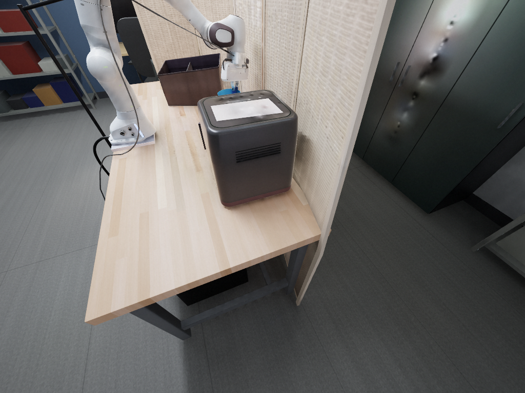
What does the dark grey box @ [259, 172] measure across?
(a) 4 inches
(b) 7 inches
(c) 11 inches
(c)
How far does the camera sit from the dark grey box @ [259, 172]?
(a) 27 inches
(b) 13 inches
(a)
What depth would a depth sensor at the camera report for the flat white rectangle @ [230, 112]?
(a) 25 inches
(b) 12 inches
(a)
